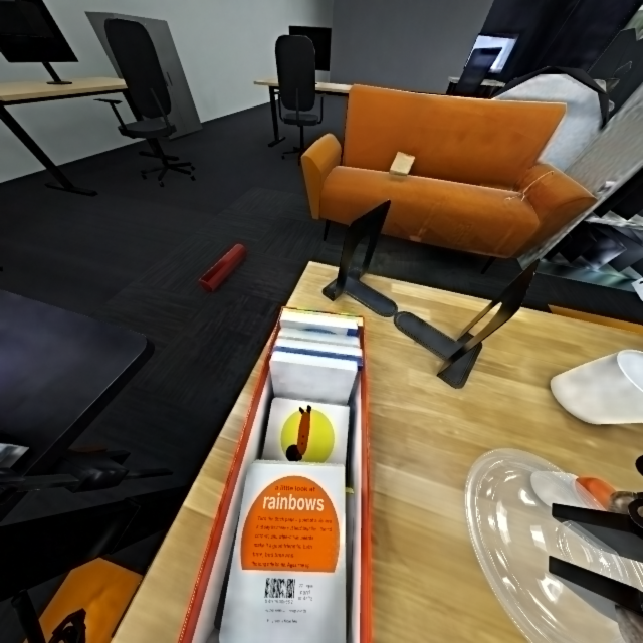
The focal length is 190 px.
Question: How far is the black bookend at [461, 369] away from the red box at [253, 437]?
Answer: 314 mm or so.

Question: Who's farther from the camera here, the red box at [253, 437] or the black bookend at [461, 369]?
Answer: That would be the black bookend.

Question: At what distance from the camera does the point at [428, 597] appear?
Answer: Roughly 174 mm.

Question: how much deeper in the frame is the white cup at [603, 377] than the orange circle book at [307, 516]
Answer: About 76 mm.

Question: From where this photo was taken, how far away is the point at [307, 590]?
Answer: 141 mm from the camera.

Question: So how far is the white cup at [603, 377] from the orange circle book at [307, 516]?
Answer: Estimated: 379 mm.

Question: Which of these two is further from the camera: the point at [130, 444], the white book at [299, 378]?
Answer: The more distant is the point at [130, 444].

